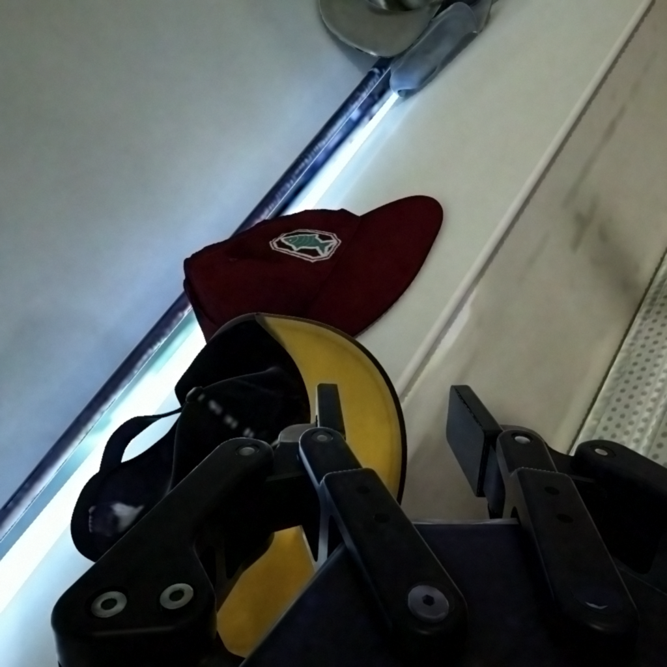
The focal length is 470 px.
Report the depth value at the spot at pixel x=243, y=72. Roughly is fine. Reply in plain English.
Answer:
The spot at pixel x=243, y=72 is at a depth of 26 inches.
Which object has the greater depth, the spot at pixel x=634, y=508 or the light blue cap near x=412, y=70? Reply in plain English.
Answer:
Between the spot at pixel x=634, y=508 and the light blue cap near x=412, y=70, the more distant from the lens is the light blue cap near x=412, y=70.
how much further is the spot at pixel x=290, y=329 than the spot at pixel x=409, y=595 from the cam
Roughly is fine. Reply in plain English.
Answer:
The distance from the camera to the spot at pixel x=290, y=329 exceeds that to the spot at pixel x=409, y=595 by 8 inches.
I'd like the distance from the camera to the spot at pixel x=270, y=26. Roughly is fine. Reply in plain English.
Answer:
As far as I can tell, the spot at pixel x=270, y=26 is 27 inches from the camera.
